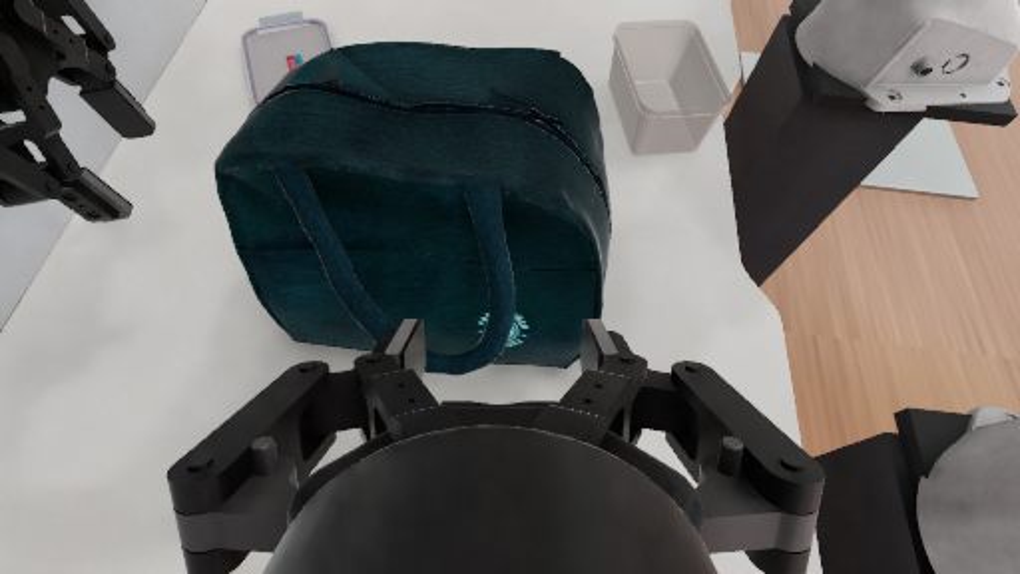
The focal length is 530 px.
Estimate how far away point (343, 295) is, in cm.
25.3
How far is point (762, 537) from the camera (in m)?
0.109
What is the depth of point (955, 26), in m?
0.490
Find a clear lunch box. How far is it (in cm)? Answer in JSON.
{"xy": [652, 98], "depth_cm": 54.4}
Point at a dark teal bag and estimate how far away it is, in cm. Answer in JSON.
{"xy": [399, 234], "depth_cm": 28.9}
